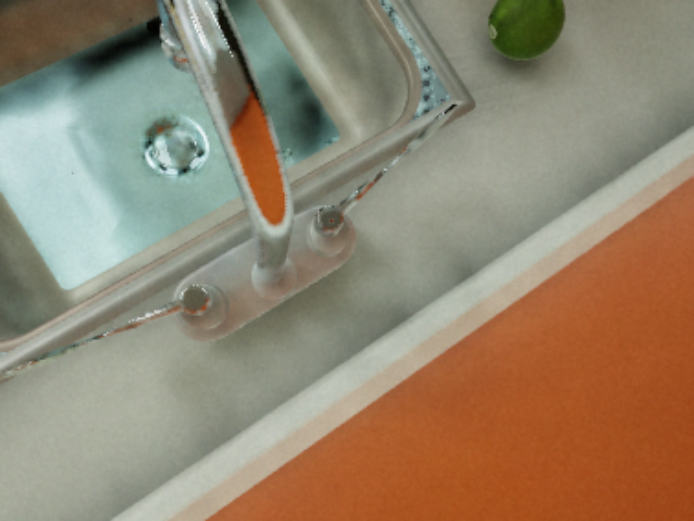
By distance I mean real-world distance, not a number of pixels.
Between pixel (x=180, y=520) and pixel (x=90, y=92), the distance is 43 cm.
distance from the green lime near (x=533, y=32) to the faucet handle near (x=333, y=222) is roughly 24 cm
Of the pair pixel (x=614, y=323) and the faucet spout near (x=243, y=121), the one farther out is pixel (x=614, y=323).
The faucet spout near (x=243, y=121) and pixel (x=502, y=395) are 13 cm apart.
The camera is separated from pixel (x=623, y=121) by 43 cm.
distance from pixel (x=614, y=323) to pixel (x=201, y=74) is roughly 16 cm
